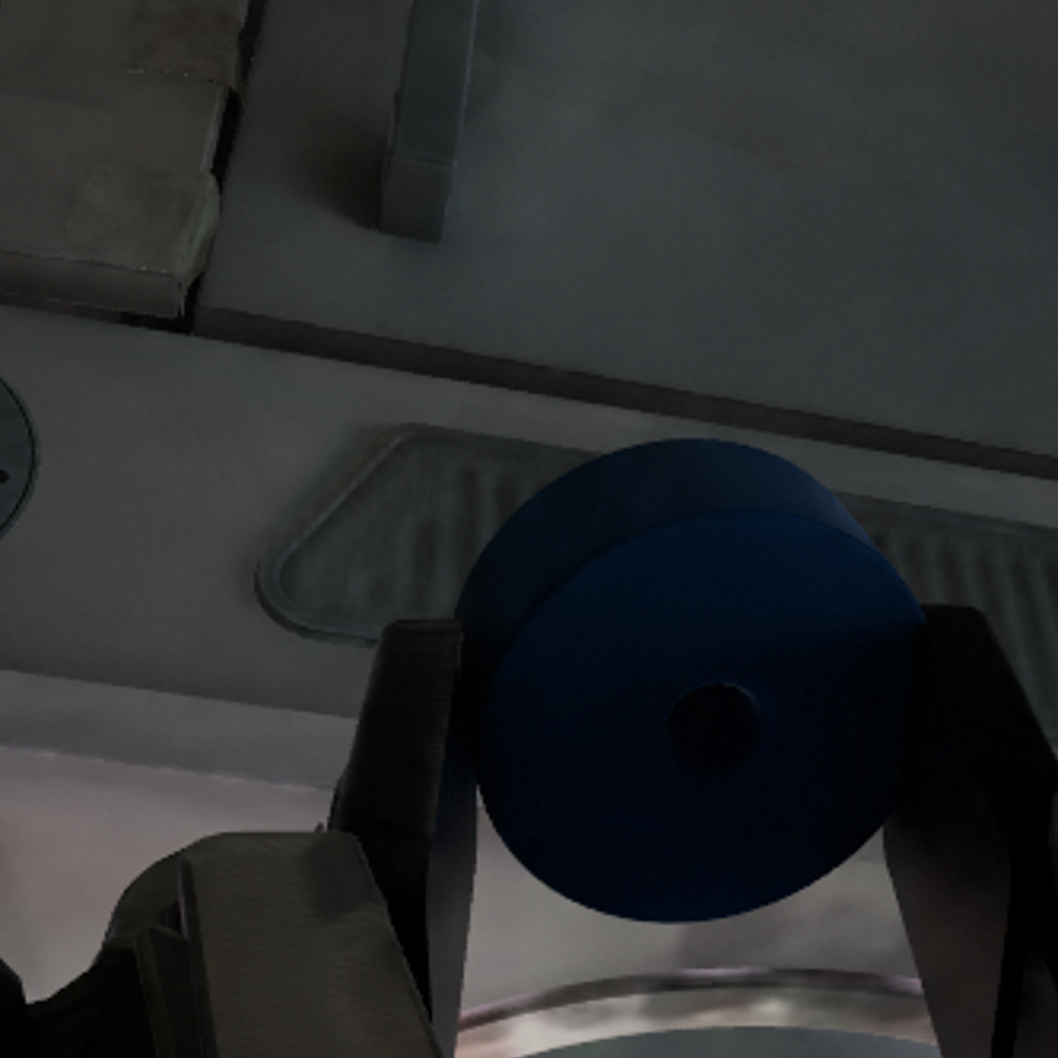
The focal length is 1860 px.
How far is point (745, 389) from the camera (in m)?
0.311
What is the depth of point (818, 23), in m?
0.407
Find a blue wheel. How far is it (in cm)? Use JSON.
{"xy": [617, 621], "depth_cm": 12.9}
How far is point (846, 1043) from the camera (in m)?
0.379
